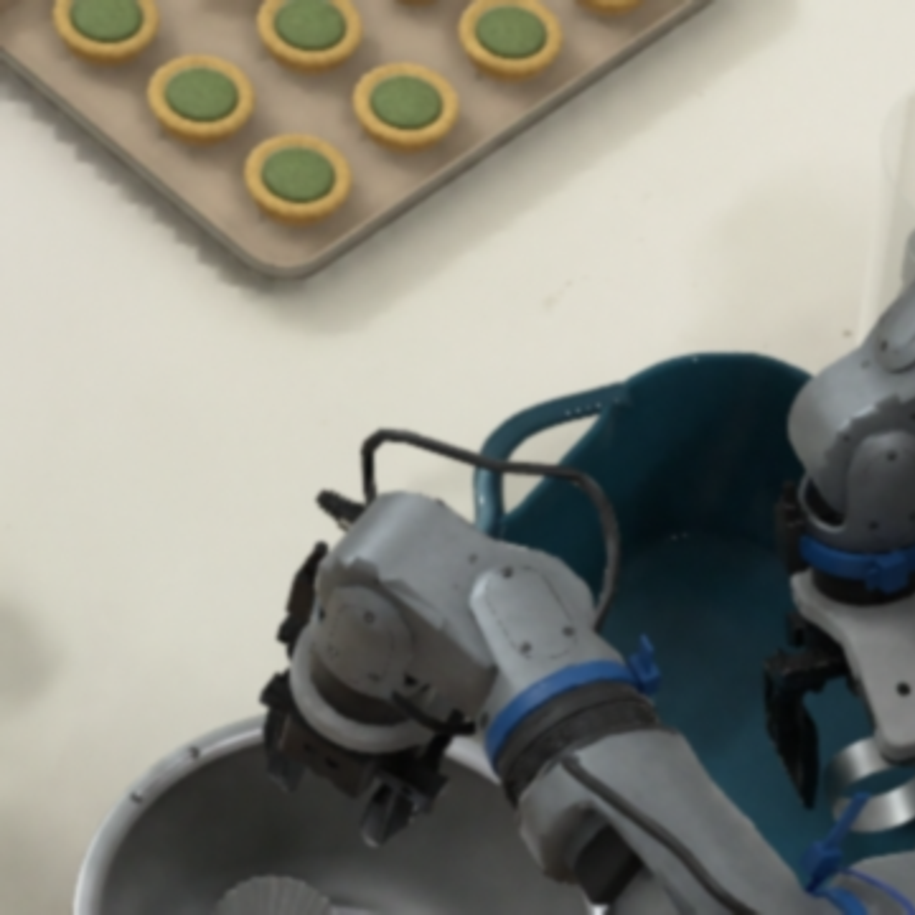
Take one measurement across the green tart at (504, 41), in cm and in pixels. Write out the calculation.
Physical size ≈ 4.9 cm
Endpoints: (460, 41), (563, 41)
Apparent size = 563 - 460 = 103 px
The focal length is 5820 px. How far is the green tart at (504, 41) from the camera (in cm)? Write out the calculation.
Depth = focal length * physical size / apparent size = 5820 * 4.9 / 103 = 276.9 cm
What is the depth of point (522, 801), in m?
2.064
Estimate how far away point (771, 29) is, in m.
2.798
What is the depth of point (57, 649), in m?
2.502
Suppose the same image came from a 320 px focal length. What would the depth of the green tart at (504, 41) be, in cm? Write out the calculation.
Depth = focal length * physical size / apparent size = 320 * 4.9 / 103 = 15.2 cm
